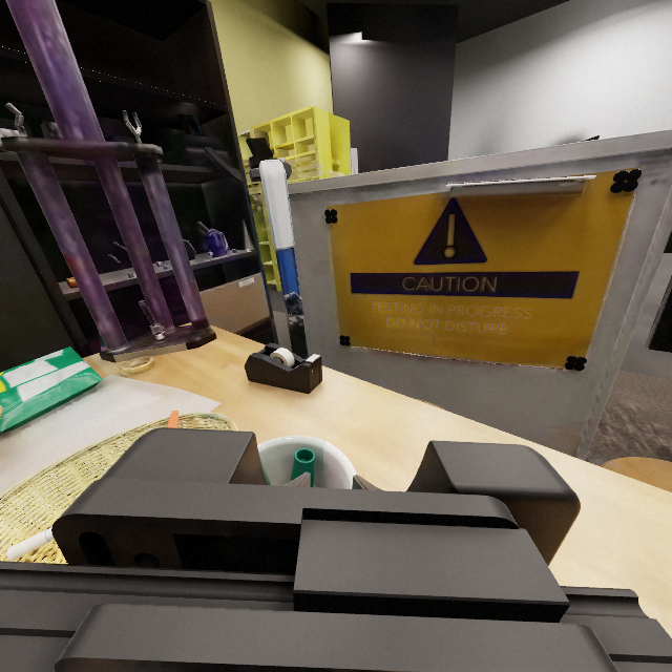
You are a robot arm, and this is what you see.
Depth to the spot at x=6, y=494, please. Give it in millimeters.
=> 262 millimeters.
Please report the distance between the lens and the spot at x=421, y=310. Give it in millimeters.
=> 1091 millimeters.
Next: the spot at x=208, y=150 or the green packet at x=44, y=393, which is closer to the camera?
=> The green packet at x=44, y=393.
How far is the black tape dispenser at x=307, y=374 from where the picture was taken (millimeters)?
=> 454 millimeters.
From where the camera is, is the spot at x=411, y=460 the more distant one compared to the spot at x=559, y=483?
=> Yes.
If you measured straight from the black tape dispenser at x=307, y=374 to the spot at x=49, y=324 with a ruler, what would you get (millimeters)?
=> 1071 millimeters.
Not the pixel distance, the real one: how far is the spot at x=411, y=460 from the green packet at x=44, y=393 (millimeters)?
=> 615 millimeters.
